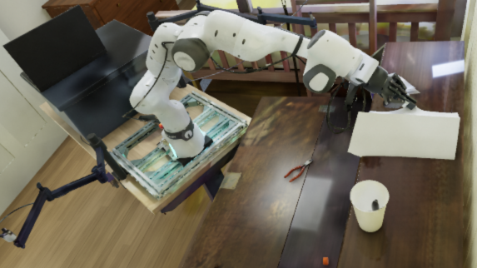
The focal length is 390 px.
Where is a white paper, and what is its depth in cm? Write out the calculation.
Location: (431, 128)
Endpoints: (353, 130), (457, 133)
Size in the image = √((457 - 353)² + (133 - 130)²) = 104 px
Actual size ≈ 27.7 cm
Distance from the camera = focal length · actual size / size in the image = 390 · 27.7 / 104 = 103.9 cm
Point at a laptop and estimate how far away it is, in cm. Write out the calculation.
Location: (45, 57)
Endpoints: (21, 69), (92, 26)
Size in the image = √((92 - 21)² + (69 - 26)²) = 83 px
Actual size ≈ 35.8 cm
Distance from the camera = focal length · actual size / size in the image = 390 · 35.8 / 83 = 168.2 cm
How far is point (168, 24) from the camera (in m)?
1.194
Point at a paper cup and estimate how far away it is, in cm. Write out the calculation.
Location: (370, 222)
Endpoints: (361, 227), (373, 180)
Size in the image = √((373 - 361)² + (227 - 180)²) = 49 px
Actual size ≈ 12.2 cm
Distance from the camera = focal length · actual size / size in the image = 390 · 12.2 / 49 = 97.1 cm
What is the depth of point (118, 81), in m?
1.830
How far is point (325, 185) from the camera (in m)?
1.390
